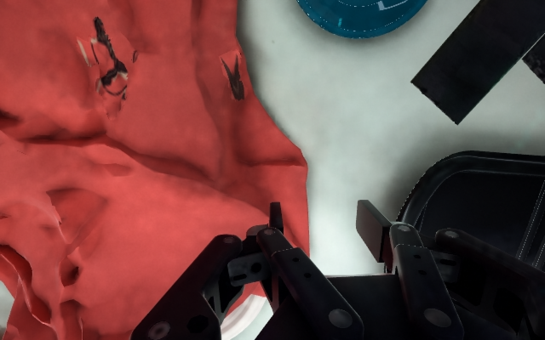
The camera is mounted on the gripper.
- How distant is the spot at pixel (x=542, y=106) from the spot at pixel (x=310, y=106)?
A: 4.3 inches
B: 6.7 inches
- B: 6.7 inches
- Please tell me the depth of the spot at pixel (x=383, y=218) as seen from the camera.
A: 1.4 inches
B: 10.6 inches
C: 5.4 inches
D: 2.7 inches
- C: 5.4 inches
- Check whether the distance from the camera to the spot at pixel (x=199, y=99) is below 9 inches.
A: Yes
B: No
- A: Yes
